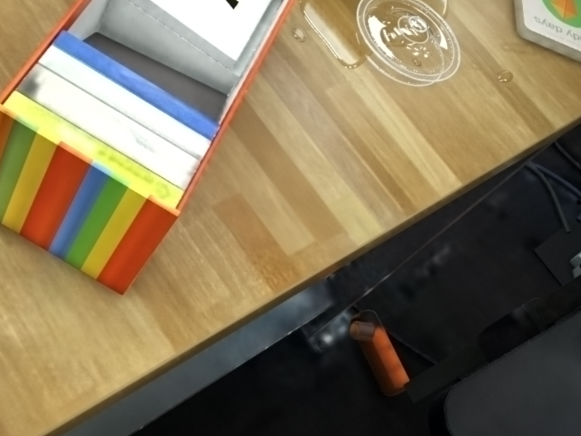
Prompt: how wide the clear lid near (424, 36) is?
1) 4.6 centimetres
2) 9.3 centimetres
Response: 2)

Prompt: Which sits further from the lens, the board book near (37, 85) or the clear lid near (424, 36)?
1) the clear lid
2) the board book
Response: 1)

